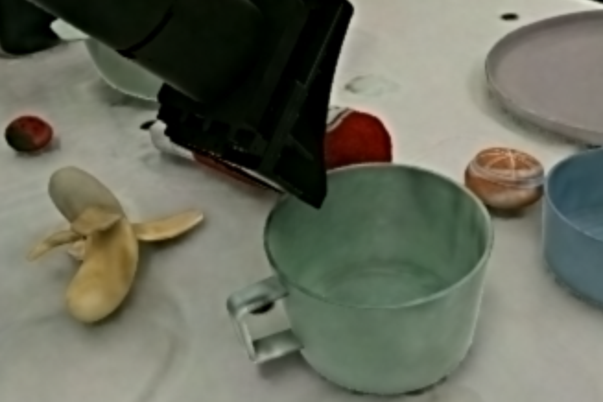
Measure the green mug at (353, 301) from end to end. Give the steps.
True span ≈ 14.1 cm
Edges: (332, 381), (392, 162)
Span in the image = √((392 - 332)² + (381 - 162)²) = 227 px
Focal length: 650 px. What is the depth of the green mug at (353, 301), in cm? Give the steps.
Depth = focal length × true span / span in the image = 650 × 14.1 / 227 = 40.4 cm
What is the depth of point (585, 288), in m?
0.403
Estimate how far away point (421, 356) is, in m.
0.346
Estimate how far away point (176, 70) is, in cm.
30.4
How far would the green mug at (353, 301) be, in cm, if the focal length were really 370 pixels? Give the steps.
Depth = focal length × true span / span in the image = 370 × 14.1 / 227 = 23.0 cm
